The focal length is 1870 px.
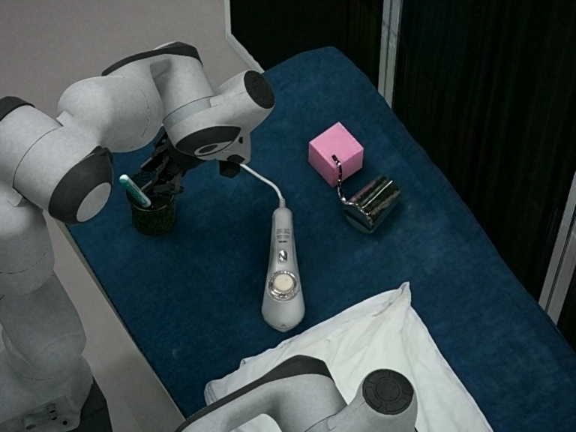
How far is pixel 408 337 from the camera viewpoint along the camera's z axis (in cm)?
321.6

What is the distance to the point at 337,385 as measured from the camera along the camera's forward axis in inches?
124.96

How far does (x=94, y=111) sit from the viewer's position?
261.2 cm

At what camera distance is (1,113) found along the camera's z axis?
260.1cm

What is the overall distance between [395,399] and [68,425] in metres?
0.822

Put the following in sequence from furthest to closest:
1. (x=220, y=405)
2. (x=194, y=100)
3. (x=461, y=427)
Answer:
(x=461, y=427) > (x=194, y=100) > (x=220, y=405)

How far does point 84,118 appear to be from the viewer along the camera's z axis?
102.92 inches

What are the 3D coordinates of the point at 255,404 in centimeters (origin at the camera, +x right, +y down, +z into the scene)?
(-4.4, 25.2, 250.1)

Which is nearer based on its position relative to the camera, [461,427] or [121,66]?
[121,66]

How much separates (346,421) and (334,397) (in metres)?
0.052

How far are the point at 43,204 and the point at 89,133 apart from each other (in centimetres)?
12.0

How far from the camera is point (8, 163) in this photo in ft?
8.486

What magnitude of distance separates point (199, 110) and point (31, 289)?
0.401 meters

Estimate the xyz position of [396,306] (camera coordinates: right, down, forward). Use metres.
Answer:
(0.188, 0.157, 3.246)

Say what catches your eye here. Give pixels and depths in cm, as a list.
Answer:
- silver metal cup [369, 215]: 326.1 cm
- white handheld steamer [279, 316]: 318.9 cm

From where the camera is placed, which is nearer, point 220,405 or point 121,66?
point 220,405

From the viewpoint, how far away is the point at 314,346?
320.9cm

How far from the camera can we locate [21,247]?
8.631 feet
